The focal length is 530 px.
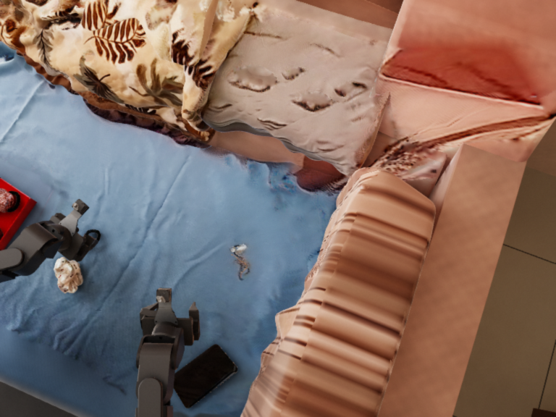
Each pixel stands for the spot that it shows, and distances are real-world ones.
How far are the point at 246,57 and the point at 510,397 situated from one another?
4.436 feet

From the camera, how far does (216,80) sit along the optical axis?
121.2 cm

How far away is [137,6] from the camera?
3.597 feet

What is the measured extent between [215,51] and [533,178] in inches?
51.46

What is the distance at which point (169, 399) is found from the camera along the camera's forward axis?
100.3cm

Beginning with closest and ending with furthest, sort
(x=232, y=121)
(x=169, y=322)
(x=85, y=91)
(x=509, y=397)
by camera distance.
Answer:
(x=169, y=322)
(x=232, y=121)
(x=85, y=91)
(x=509, y=397)

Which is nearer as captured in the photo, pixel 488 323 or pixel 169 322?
pixel 169 322

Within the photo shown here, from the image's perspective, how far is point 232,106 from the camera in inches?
48.66

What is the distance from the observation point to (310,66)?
1.15 metres

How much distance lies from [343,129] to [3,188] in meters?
0.92

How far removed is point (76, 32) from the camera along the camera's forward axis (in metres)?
1.32

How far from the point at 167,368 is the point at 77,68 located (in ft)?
2.63

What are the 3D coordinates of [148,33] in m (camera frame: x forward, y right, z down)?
(1.117, -0.272, -0.368)

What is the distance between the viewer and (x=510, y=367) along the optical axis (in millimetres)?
1730

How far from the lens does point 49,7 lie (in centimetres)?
132.7

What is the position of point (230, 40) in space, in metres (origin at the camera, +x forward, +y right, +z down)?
(1.167, -0.104, -0.370)

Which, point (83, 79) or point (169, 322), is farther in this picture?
point (83, 79)

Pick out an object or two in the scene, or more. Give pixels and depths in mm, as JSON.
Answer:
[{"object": "cream spotted scrunchie", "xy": [72, 276], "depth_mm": 1310}, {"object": "dark phone", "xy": [208, 372], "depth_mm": 1262}, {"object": "pale pillow", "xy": [321, 68], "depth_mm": 1143}]
